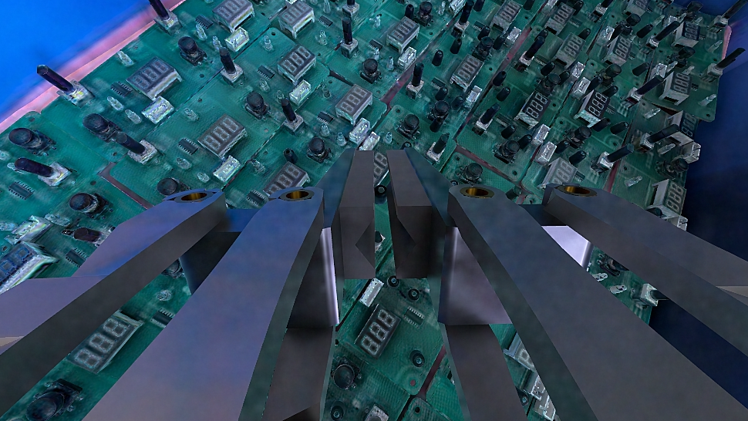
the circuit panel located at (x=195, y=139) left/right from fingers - Left by 11.1cm.
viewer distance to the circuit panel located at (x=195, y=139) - 16.9cm.
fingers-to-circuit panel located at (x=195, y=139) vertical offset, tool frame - Up by 0.5cm.
